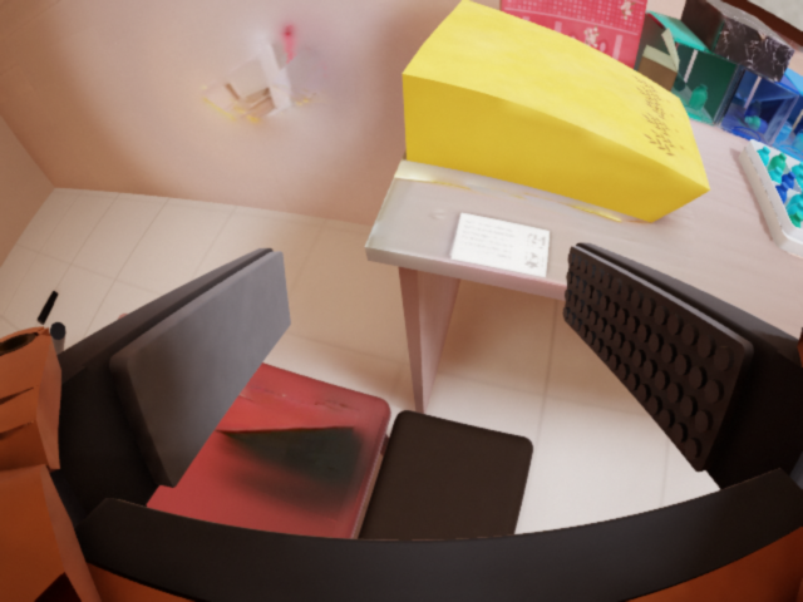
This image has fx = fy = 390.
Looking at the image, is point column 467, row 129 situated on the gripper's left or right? right
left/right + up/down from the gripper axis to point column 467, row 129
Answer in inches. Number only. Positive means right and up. 1.8, 2.8
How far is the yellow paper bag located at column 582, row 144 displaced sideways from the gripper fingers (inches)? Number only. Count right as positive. 5.7
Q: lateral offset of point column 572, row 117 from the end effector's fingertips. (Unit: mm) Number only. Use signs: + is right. 134
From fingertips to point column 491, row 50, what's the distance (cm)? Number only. 33.3
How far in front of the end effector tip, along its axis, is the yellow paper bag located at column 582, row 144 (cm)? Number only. 22.1
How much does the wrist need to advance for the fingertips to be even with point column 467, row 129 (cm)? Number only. 25.9
